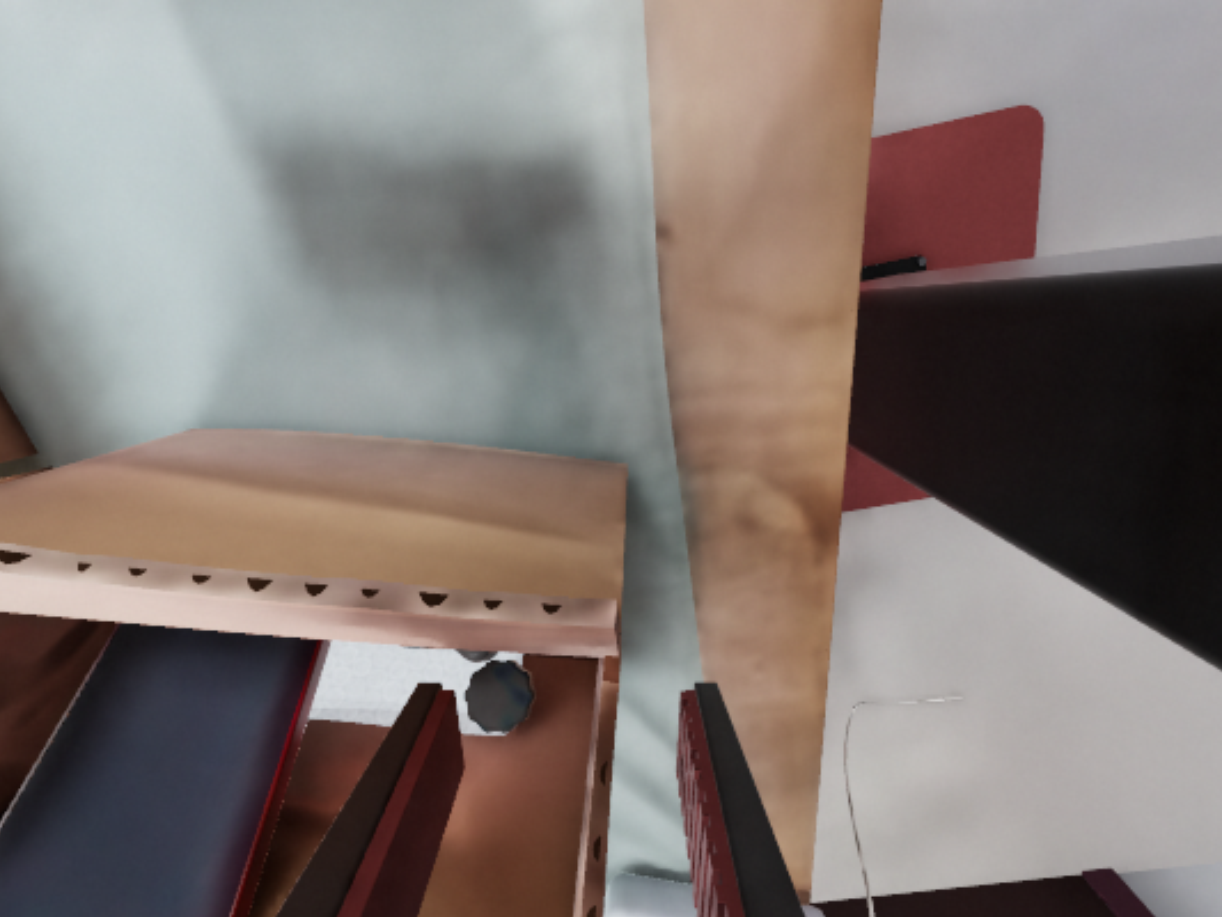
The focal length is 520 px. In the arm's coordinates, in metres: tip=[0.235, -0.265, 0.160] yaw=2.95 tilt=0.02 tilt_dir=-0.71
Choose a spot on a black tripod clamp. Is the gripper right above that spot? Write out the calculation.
Black tripod clamp: at (505, 684)
Spot straight below the gripper: (597, 495)
Offset right in the picture ≈ -0.038 m
Offset up in the picture ≈ -0.067 m
Picture right, in the arm's axes = (cos(yaw), sin(yaw)) = (cos(2.95), sin(2.95)) = (-0.982, 0.190)
Picture up, in the arm's axes = (-sin(yaw), cos(yaw)) = (-0.190, -0.982)
Move = offset right * picture right + offset up * picture up = -0.038 * (-0.982, 0.190) + (-0.067) * (-0.190, -0.982) = (0.050, 0.059) m
New position = tip + move = (0.235, -0.265) + (0.050, 0.059) = (0.285, -0.206) m
Length of the move = sqrt(0.050^2 + 0.059^2) = 0.077 m
Lined up (within 0.02 m)? 0.077 >= 0.02, so no
